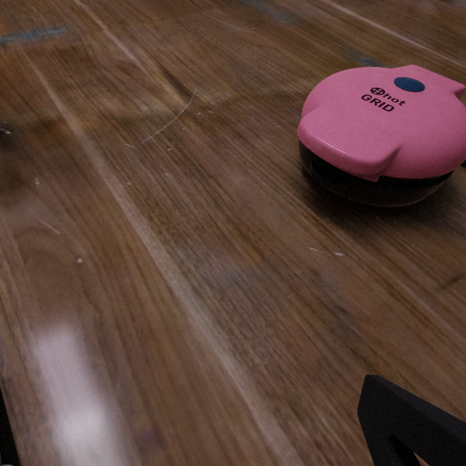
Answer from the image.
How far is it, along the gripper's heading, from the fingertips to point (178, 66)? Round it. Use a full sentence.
Along where the gripper points, the separation between its tips and point (178, 66) is 41 centimeters.
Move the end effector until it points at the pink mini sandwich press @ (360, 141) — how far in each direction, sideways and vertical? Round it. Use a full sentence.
To face the pink mini sandwich press @ (360, 141) head-on, the hand should translate 12 centimeters right and 4 centimeters up.
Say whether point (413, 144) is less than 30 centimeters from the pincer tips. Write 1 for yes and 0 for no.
1
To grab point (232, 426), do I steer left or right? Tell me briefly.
Point (232, 426) is positioned to the gripper's right.
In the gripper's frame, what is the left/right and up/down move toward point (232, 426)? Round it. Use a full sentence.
It's 3 centimeters right and 9 centimeters down in the gripper's frame.
